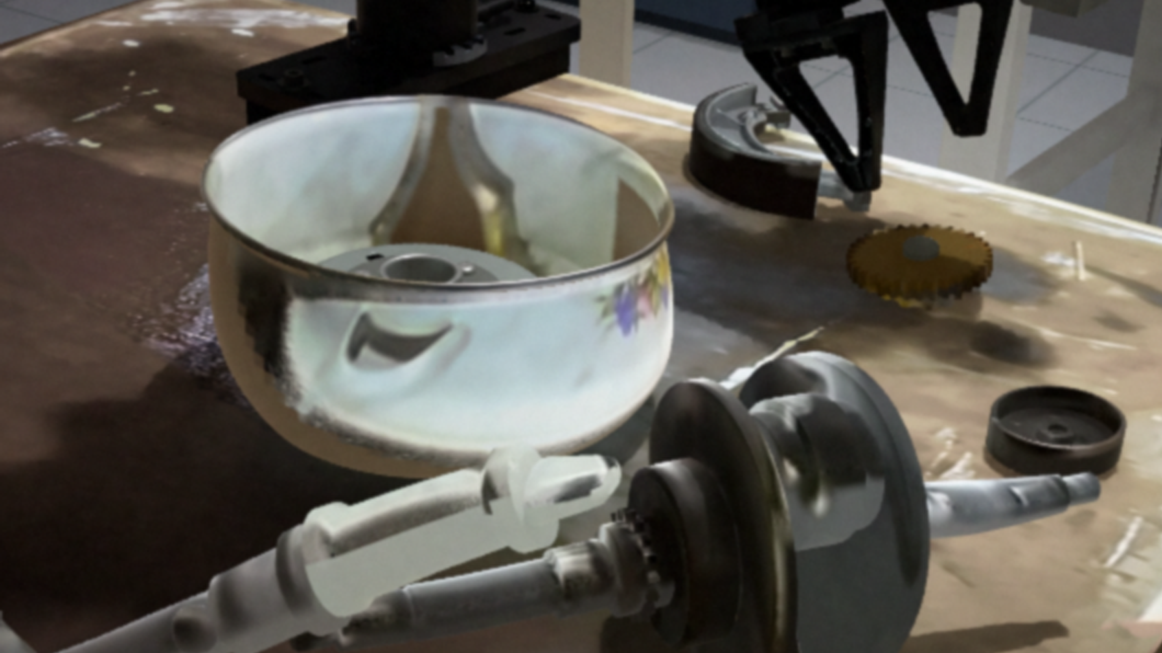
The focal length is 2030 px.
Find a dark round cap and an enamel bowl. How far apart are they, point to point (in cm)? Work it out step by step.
Dark round cap: at (1059, 446), depth ≈ 76.8 cm
Enamel bowl: at (359, 179), depth ≈ 83.7 cm
Difference in the image plane ≈ 29.8 cm
Depth difference = 83.7 - 76.8 = 6.9 cm
Distance = √(difference in the image plane² + depth difference²) = √(29.8² + 6.9²) = 30.6 cm
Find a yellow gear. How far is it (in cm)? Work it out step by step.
Location: (925, 265)
Edge pixels: (846, 255), (990, 275)
Apparent size = √((990 - 846)² + (275 - 255)²) = 145 px
True size ≈ 6.5 cm
Distance from the camera = focal length × true size / apparent size = 2030 × 6.5 / 145 = 91.0 cm
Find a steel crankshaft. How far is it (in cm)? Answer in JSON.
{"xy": [717, 563], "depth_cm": 59.1}
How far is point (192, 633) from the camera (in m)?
0.446
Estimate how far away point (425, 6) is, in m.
1.024
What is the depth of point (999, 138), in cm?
205.1
